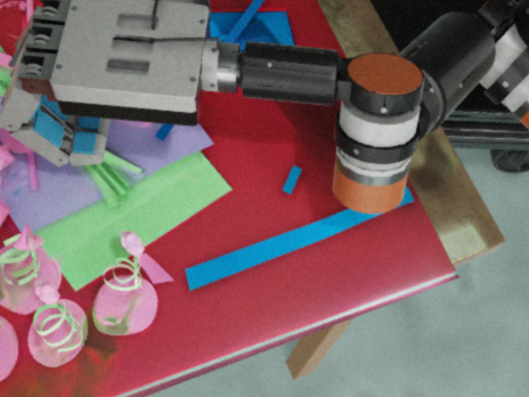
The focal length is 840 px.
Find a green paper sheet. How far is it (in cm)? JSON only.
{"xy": [76, 244], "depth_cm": 79.9}
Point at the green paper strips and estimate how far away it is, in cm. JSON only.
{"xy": [1, 73], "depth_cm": 83.5}
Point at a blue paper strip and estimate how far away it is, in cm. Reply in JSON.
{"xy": [211, 270], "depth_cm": 82.0}
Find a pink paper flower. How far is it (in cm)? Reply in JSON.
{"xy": [117, 297], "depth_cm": 79.1}
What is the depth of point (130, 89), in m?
0.663
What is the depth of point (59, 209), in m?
0.805
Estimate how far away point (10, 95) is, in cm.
67.8
